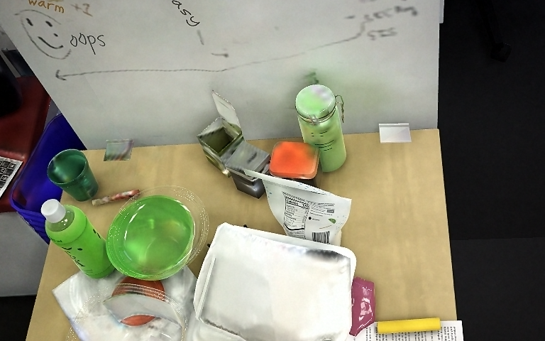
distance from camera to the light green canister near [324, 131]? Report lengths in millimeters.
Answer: 1171 millimetres
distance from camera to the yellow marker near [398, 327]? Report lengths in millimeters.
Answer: 1078 millimetres
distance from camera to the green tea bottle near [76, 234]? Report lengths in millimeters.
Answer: 1120 millimetres
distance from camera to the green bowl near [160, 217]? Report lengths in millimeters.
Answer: 1192 millimetres
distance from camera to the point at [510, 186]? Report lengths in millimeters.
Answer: 2021 millimetres
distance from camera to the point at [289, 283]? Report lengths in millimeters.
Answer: 1048 millimetres
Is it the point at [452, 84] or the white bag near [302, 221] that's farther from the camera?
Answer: the point at [452, 84]
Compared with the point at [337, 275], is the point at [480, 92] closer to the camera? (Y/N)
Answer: N
